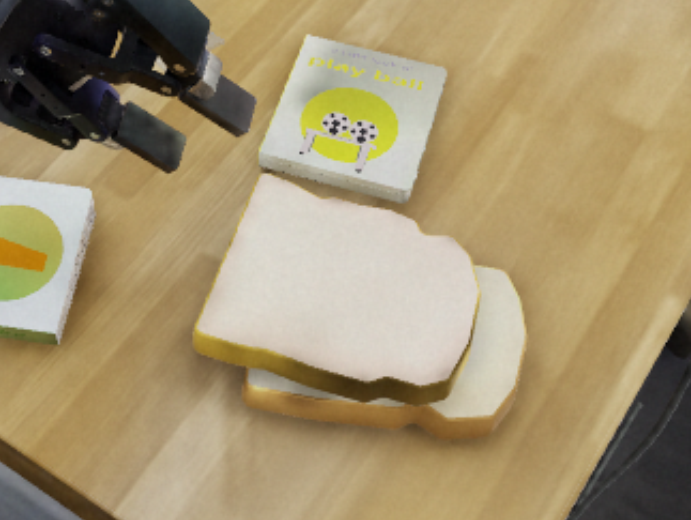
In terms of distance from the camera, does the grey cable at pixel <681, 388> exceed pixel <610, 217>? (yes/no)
yes
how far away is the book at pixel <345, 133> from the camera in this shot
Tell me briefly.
72.5 centimeters.
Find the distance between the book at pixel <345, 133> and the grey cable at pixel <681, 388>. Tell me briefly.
They're about 30.7 centimeters apart.
